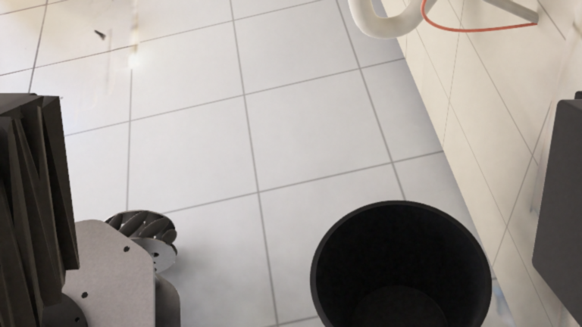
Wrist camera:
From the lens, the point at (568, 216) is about 7.5 centimeters away.
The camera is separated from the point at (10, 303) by 6.8 centimeters.
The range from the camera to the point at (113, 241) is 106.8 centimeters.
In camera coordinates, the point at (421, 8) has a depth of 65.5 centimeters.
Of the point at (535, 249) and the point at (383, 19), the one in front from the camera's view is the point at (535, 249).
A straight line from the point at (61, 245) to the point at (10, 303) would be 1.6 centimeters long.
